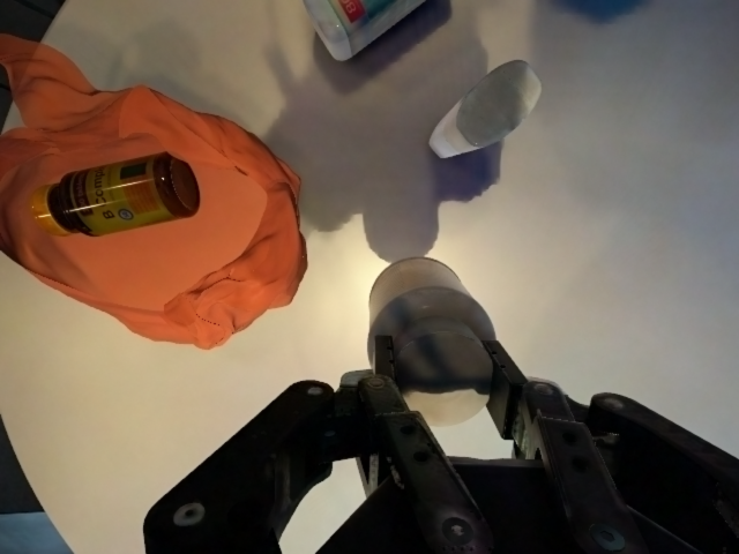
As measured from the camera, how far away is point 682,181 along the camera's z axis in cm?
32.2

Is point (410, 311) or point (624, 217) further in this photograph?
point (624, 217)

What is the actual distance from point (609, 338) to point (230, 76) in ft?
1.252

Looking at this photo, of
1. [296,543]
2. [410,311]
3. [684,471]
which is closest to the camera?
[684,471]

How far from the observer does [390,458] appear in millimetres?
86

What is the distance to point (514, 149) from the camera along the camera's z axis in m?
0.319

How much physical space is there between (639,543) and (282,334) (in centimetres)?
31.7

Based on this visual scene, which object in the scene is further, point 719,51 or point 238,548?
point 719,51

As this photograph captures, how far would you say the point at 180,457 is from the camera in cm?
39.2

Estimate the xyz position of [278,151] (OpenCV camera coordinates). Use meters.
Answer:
(-0.073, -0.100, 0.324)

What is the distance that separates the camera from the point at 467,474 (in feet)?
0.294

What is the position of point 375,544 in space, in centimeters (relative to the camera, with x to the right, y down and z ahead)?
(0.1, 4.8, 7.2)

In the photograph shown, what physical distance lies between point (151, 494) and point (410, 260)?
1.226ft

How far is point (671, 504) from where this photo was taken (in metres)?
0.100

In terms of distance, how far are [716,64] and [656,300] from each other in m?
0.185

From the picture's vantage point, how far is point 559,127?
0.315 metres

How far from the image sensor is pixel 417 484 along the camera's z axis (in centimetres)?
7.8
